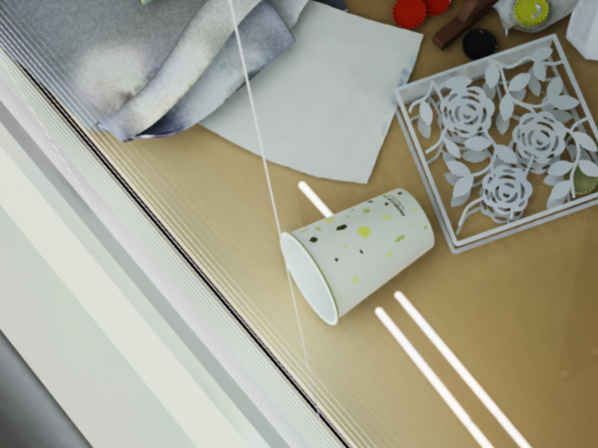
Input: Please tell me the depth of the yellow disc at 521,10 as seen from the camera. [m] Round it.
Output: 1.16 m
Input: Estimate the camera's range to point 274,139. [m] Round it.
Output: 1.13 m
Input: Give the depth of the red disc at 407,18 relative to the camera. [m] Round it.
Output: 1.17 m
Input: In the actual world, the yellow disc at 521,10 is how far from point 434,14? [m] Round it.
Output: 0.08 m
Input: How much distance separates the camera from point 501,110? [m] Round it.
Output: 1.10 m
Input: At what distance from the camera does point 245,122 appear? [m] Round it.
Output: 1.14 m
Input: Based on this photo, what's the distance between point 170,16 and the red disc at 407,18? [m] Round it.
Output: 0.23 m
